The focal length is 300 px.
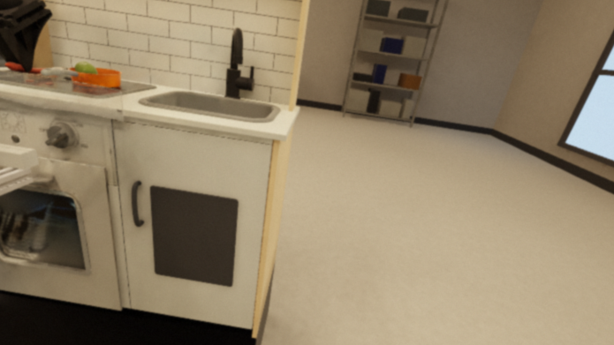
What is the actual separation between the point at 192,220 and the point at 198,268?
0.357ft

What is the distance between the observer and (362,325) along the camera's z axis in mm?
987

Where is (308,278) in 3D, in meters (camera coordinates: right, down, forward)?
(0.005, 0.411, 1.151)

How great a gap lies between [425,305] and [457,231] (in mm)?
715

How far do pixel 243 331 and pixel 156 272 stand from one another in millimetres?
228

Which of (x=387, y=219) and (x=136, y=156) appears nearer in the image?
(x=136, y=156)

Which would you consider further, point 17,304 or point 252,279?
point 17,304

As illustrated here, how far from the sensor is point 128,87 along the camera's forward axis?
604mm

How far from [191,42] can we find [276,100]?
0.760 feet

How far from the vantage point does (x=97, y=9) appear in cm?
65.6

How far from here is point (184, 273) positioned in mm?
577

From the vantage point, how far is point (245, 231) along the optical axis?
1.760 ft

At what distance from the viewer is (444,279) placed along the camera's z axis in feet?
4.19

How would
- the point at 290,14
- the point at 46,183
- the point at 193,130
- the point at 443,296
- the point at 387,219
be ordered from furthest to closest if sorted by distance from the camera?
the point at 387,219 → the point at 443,296 → the point at 290,14 → the point at 46,183 → the point at 193,130

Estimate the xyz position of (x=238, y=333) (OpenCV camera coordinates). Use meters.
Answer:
(-0.149, 0.350, 0.640)

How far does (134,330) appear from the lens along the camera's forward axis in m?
0.65

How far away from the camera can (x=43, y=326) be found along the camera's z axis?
665mm
